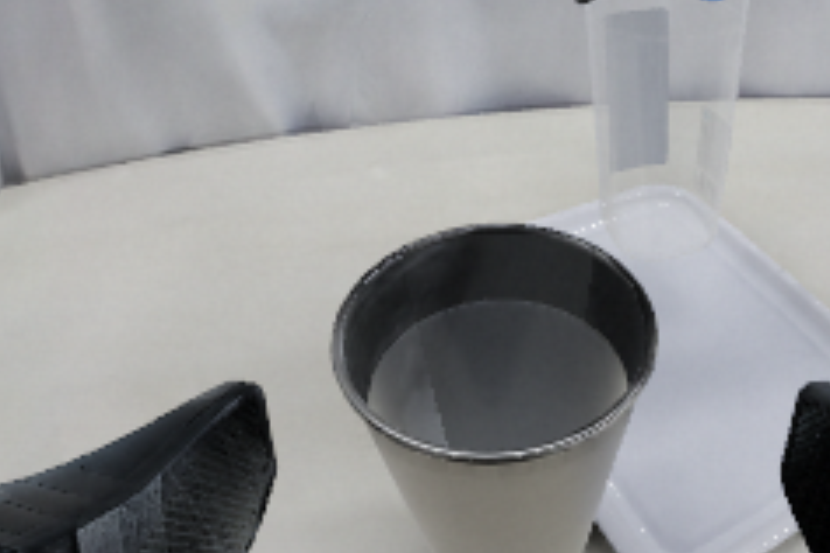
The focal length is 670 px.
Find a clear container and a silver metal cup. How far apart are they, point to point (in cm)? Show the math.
Clear container: pixel (642, 64), depth ≈ 27.0 cm
Silver metal cup: pixel (453, 369), depth ≈ 20.7 cm
Difference across the image ≈ 14.2 cm
Depth difference = 27.0 - 20.7 = 6.3 cm
Distance = √(difference across the image² + depth difference²) = √(14.2² + 6.3²) = 15.5 cm
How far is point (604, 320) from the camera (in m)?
0.211
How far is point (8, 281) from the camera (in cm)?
43.7
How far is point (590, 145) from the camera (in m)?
0.532
